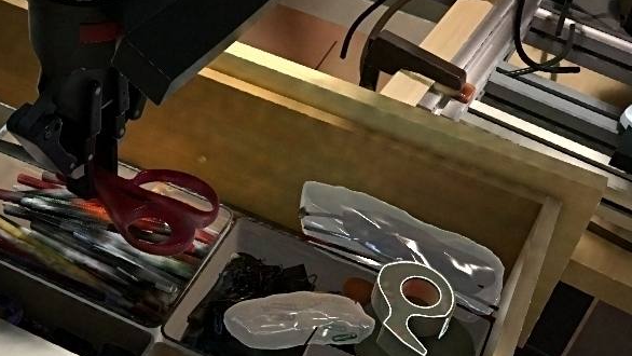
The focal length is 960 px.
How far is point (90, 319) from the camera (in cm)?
75.5
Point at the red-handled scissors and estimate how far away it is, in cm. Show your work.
Location: (123, 203)
Opposite edges: (103, 208), (217, 216)
Apparent size = √((217 − 103)² + (216 − 208)²) = 114 px
Real size ≈ 8.0 cm
Distance from the camera = focal length × real size / apparent size = 960 × 8.0 / 114 = 67.4 cm
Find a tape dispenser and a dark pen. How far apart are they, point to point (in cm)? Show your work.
Tape dispenser: pixel (417, 312), depth ≈ 73.2 cm
Dark pen: pixel (136, 274), depth ≈ 78.9 cm
Difference in the image plane ≈ 22.0 cm
Depth difference = 78.9 − 73.2 = 5.7 cm
Total distance = √(difference in the image plane² + depth difference²) = √(22.0² + 5.7²) = 22.7 cm
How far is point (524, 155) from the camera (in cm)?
76.5
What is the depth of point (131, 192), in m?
0.685
